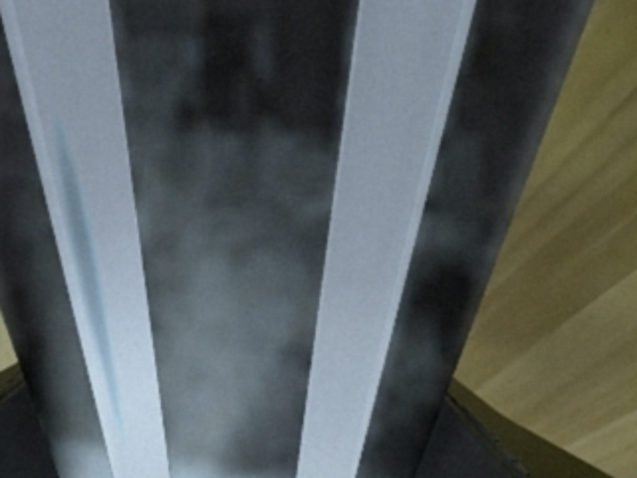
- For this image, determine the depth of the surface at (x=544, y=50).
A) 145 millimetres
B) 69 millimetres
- B
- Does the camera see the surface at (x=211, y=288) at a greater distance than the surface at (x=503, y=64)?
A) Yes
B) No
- A
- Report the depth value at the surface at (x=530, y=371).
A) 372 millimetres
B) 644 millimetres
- A
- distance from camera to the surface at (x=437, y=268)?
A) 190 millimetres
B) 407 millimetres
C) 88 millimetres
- C
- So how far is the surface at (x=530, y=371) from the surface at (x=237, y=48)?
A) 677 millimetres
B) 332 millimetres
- B
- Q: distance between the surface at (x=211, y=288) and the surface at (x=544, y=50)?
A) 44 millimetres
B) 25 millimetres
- A
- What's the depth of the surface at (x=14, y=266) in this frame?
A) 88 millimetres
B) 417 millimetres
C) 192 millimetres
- A
